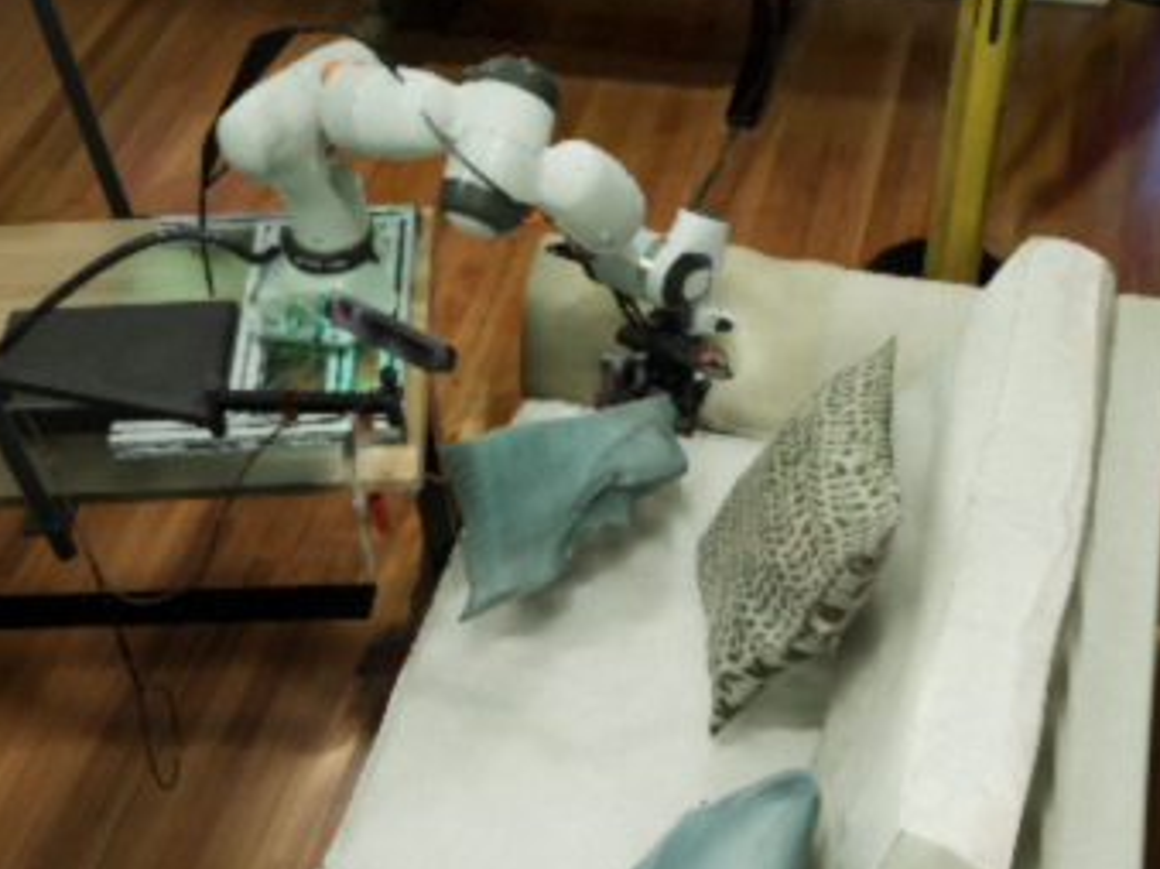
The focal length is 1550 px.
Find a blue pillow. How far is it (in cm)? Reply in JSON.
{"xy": [518, 511], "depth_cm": 219.8}
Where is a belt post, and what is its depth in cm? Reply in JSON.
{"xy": [987, 124], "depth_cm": 253.2}
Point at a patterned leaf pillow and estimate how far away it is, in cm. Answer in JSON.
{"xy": [819, 504], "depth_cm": 195.7}
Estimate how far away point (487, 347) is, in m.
3.411
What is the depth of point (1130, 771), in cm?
176.7
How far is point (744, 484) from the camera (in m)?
2.200
